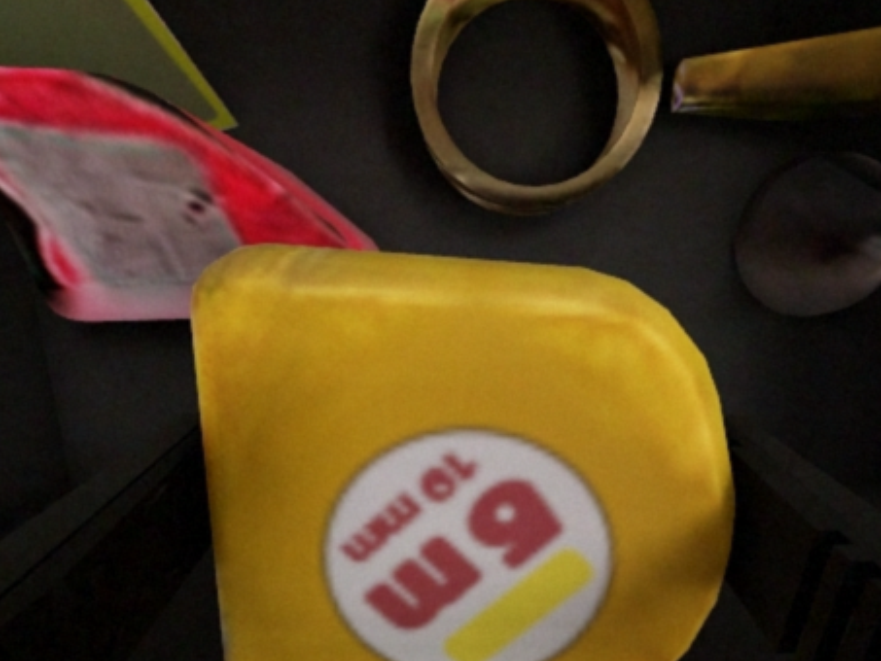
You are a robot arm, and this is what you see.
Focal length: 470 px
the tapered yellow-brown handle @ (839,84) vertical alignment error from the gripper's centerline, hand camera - Up by 72 mm.
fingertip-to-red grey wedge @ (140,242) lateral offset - Left by 94 mm.
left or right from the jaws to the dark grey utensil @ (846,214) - Right.
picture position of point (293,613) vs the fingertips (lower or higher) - Lower.
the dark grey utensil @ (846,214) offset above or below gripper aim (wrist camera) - Up by 31 mm.
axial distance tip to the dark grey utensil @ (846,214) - 105 mm.
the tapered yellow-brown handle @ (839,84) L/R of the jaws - Right.
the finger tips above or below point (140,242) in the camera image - Below.
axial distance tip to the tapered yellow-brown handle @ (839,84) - 117 mm.
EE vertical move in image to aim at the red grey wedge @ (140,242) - Up.
